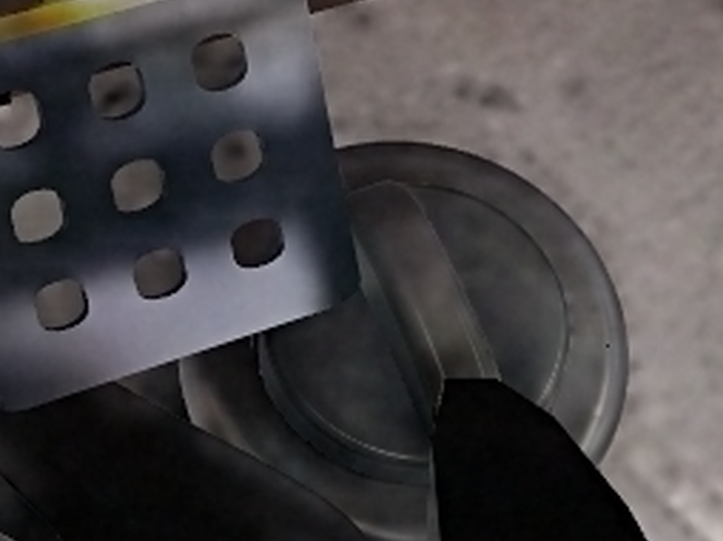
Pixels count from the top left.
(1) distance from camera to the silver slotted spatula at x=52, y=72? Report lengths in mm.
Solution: 114 mm
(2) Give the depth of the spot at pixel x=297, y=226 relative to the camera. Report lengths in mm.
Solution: 130 mm
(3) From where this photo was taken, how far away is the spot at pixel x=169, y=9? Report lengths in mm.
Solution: 112 mm
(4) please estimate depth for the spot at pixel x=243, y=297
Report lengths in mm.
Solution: 135 mm
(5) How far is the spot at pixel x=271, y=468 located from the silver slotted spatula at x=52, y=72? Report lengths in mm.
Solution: 85 mm
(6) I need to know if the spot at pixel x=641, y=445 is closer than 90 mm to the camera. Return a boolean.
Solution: false
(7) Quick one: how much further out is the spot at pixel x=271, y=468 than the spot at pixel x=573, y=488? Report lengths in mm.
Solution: 47 mm
